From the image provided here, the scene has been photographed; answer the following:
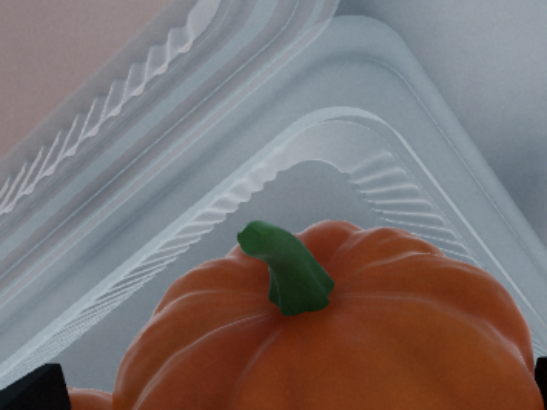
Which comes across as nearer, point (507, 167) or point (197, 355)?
point (197, 355)

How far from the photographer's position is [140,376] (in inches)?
3.63

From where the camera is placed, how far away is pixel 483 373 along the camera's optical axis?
0.077 metres

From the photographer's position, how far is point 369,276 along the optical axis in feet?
0.320

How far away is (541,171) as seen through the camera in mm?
142

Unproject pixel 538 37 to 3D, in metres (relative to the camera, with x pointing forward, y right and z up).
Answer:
(0.123, 0.070, 0.044)

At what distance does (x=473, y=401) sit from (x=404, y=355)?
12mm

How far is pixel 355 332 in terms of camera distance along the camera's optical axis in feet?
0.274

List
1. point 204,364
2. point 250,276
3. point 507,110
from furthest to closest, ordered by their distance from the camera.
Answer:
1. point 507,110
2. point 250,276
3. point 204,364

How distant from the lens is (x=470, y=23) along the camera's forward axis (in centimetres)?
12.0

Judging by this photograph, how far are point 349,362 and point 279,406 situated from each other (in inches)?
0.49

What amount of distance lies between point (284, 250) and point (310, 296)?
1.7 cm

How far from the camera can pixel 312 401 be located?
74 millimetres

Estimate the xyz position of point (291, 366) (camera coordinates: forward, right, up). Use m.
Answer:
(0.080, 0.003, -0.026)

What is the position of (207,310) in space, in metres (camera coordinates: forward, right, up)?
(0.097, -0.013, -0.020)

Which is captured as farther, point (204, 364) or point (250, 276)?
point (250, 276)

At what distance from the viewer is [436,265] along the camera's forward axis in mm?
96

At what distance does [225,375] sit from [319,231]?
0.044 m

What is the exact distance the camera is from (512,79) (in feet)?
0.419

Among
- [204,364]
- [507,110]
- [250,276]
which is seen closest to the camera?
[204,364]

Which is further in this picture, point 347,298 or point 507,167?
point 507,167

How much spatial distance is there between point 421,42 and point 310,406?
9.2 cm

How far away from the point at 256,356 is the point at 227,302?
0.018m
